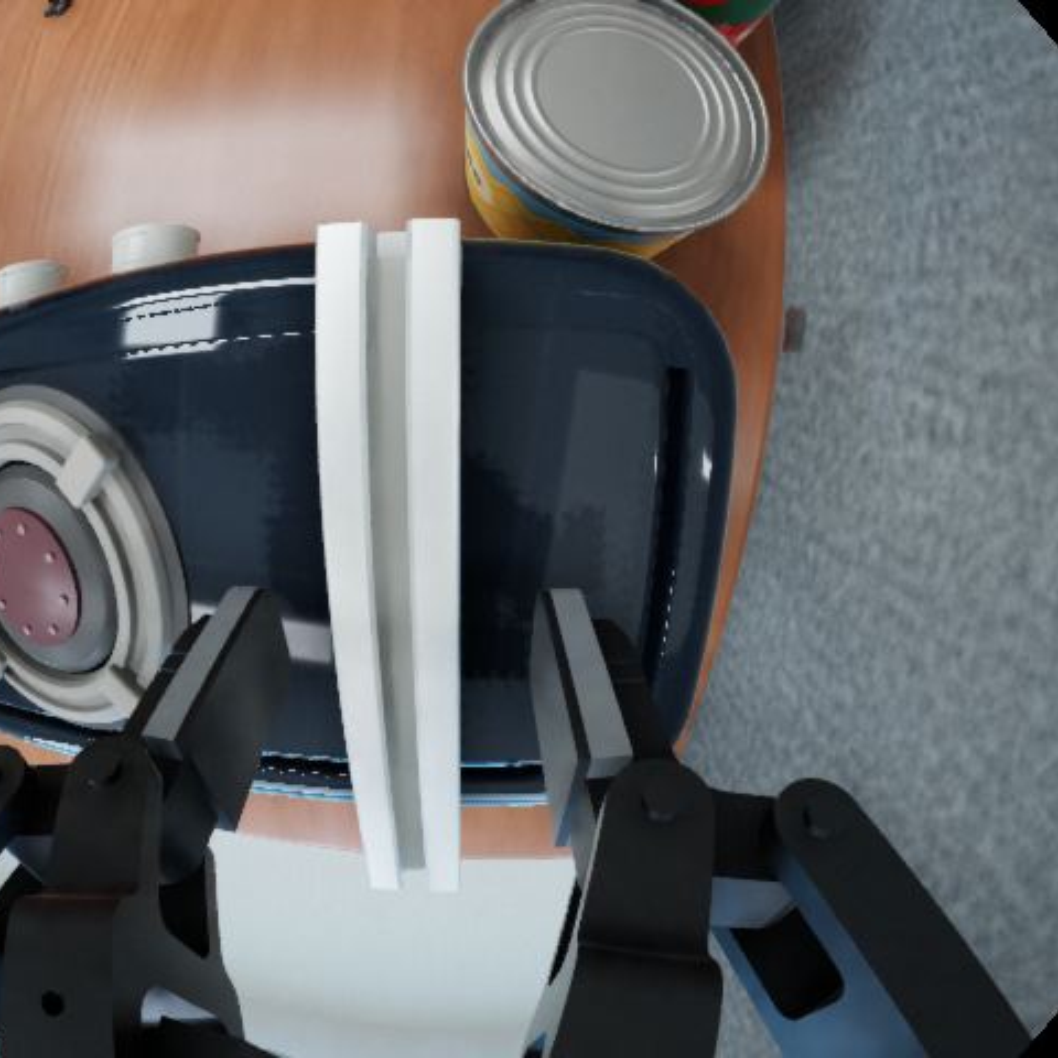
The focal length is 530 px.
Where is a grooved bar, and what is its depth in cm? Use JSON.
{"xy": [408, 655], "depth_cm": 8.8}
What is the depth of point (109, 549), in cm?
9.6
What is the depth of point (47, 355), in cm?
9.0
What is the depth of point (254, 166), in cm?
13.0
